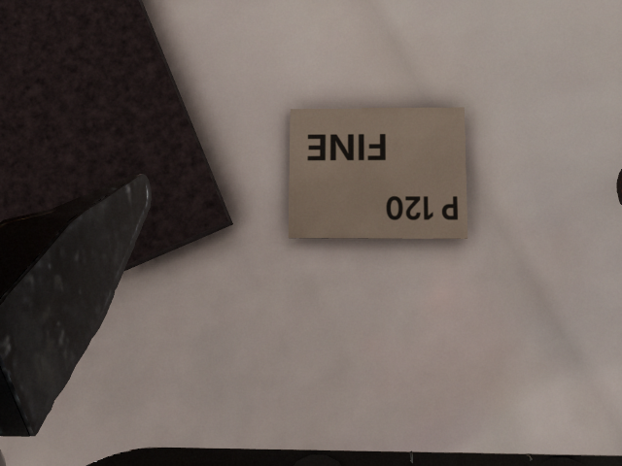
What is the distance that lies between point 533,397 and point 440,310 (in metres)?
0.04

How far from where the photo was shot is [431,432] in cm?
17.2

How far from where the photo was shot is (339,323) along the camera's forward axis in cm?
17.8

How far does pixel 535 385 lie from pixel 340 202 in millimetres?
85

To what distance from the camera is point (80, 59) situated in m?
0.19

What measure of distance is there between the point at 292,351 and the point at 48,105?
0.12 meters

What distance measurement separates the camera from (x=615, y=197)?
179 millimetres

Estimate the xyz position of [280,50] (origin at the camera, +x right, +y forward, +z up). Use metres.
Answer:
(-0.011, 0.192, 0.064)

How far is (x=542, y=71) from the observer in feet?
0.61

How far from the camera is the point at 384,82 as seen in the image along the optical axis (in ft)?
0.62

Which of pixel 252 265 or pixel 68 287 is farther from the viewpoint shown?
pixel 252 265

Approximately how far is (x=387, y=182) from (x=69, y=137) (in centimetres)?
10.7

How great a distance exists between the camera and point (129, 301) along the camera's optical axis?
0.18 m

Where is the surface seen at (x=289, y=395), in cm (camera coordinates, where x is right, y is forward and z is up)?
(-0.7, 17.6, -5.2)

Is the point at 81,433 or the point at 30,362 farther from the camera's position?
the point at 81,433

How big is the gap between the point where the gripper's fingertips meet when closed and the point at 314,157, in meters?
0.06

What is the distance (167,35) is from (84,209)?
0.12m

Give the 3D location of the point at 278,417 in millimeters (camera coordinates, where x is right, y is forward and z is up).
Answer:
(-10, 176, -59)

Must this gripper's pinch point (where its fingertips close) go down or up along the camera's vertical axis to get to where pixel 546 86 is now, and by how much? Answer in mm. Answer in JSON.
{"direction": "up", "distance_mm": 32}

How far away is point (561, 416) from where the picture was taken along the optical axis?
171 mm

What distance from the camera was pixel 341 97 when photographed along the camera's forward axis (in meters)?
0.19

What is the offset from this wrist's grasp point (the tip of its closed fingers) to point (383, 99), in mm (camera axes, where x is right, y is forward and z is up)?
(10, 58, 29)

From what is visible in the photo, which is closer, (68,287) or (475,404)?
(68,287)

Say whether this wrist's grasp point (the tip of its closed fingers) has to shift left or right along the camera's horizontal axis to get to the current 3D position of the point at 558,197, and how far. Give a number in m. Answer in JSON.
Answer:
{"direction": "right", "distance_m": 0.066}
